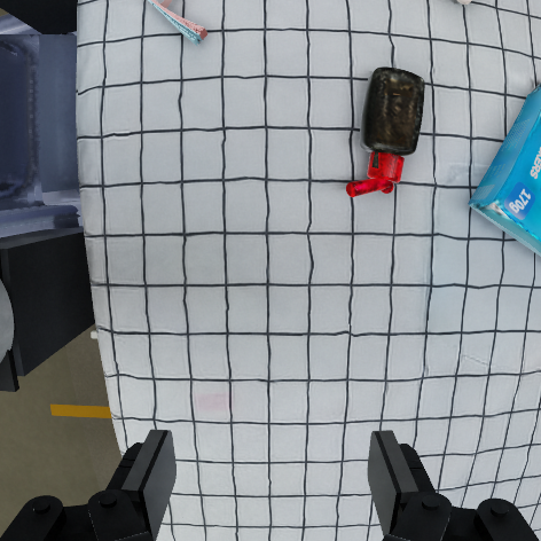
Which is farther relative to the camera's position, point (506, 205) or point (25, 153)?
point (25, 153)

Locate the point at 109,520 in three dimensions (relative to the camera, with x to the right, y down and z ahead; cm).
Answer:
(-4.1, 6.2, 9.7)

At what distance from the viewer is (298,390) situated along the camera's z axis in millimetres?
429

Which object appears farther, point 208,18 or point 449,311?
point 449,311

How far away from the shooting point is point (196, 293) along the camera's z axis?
41.4 cm

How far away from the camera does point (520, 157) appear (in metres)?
0.34

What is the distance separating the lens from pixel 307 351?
0.42m

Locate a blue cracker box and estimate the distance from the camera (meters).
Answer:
(540, 163), 0.342 meters

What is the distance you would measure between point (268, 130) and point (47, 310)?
33.5 centimetres

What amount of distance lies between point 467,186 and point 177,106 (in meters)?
0.28

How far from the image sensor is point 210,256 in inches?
16.13

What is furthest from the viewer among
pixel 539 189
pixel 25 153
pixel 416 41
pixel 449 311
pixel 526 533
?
pixel 25 153

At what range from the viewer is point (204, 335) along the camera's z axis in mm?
423

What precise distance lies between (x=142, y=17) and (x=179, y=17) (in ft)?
0.15

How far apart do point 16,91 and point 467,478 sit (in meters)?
0.73

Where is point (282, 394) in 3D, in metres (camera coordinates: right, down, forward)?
(0.012, 0.121, 0.430)

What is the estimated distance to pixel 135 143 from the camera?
39.4 cm

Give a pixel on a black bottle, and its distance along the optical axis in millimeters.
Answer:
[384,117], 355 millimeters

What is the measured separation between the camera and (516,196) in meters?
0.34
